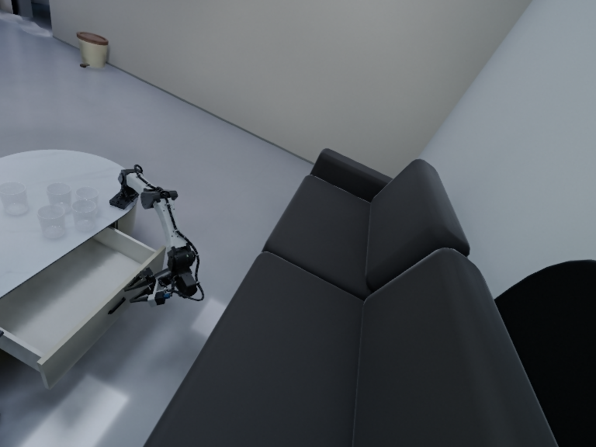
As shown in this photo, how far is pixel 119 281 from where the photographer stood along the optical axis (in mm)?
1063

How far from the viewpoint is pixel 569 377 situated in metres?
0.72

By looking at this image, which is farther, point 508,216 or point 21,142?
point 21,142

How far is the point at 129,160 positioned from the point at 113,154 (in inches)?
4.75

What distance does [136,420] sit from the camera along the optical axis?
3.081ft

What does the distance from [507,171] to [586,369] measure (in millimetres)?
1100

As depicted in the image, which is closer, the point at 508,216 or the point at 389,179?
the point at 508,216

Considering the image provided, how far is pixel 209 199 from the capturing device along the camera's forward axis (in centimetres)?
206.0

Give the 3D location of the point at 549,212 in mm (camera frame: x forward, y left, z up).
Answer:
(1179, -902, 42)

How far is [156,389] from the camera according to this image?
1.03 meters

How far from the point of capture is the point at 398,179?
5.985 ft

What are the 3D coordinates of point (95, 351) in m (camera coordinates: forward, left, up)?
(1.031, 0.809, -0.508)

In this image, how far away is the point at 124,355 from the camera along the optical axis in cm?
106.6

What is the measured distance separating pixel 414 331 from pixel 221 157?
2.26 metres

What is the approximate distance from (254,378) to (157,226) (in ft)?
3.92

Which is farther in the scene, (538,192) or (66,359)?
(538,192)

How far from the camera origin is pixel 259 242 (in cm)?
193.1

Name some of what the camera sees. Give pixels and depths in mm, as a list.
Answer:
- clear cup [46, 213]: 892 mm
